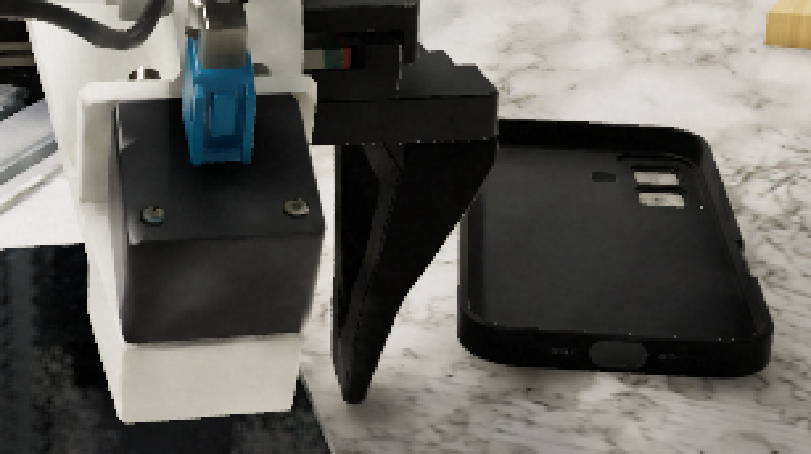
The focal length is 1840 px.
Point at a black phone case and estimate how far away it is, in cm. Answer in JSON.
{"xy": [532, 265], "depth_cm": 48.3}
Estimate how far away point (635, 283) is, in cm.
47.3
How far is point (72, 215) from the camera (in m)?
0.515
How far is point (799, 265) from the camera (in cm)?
49.5
